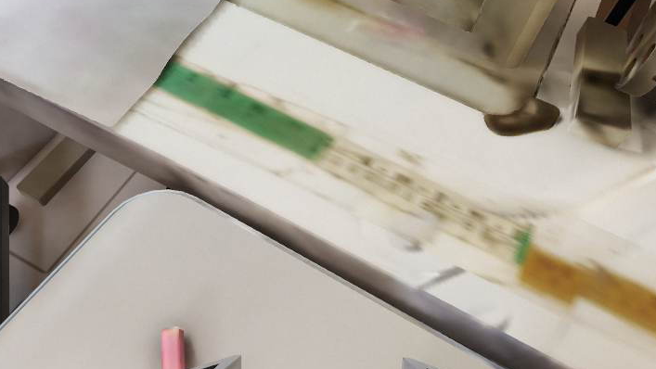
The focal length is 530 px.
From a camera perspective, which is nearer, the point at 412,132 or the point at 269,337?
the point at 269,337

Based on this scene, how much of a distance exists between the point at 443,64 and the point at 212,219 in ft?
0.506

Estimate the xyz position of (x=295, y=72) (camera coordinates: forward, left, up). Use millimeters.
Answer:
(286, 17, 60)

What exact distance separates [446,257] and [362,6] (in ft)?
0.535

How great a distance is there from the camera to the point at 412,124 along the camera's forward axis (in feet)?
0.901

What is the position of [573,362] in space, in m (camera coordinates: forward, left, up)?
(0.218, -0.100, -0.072)

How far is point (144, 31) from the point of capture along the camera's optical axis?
28.4 centimetres

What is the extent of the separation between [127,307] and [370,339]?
105 millimetres

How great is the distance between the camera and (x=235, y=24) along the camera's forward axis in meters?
0.302

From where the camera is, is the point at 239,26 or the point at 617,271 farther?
the point at 239,26

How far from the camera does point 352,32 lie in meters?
0.307

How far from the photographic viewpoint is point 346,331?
229mm

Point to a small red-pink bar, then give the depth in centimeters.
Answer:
(173,347), 20.7 centimeters

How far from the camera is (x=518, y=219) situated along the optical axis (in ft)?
0.822

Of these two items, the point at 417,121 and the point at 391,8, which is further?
the point at 391,8

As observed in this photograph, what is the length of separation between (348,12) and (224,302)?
0.604ft

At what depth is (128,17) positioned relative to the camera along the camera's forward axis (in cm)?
28.6

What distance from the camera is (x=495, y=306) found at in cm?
22.7
